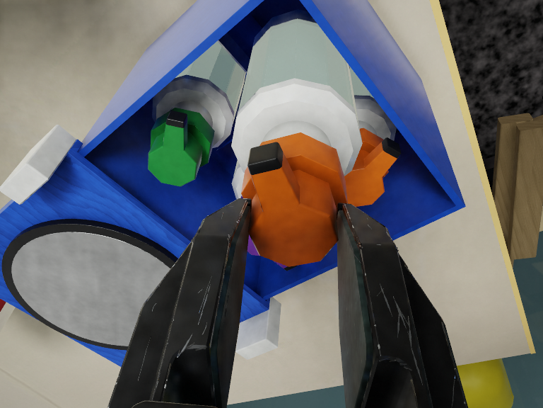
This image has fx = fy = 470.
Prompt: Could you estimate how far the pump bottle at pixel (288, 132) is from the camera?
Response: It's roughly 133 millimetres from the lens.

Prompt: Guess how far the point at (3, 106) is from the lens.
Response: About 324 millimetres from the camera.

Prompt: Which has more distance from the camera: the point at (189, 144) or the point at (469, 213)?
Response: The point at (469, 213) lies farther out.

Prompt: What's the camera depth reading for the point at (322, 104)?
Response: 134 millimetres from the camera.

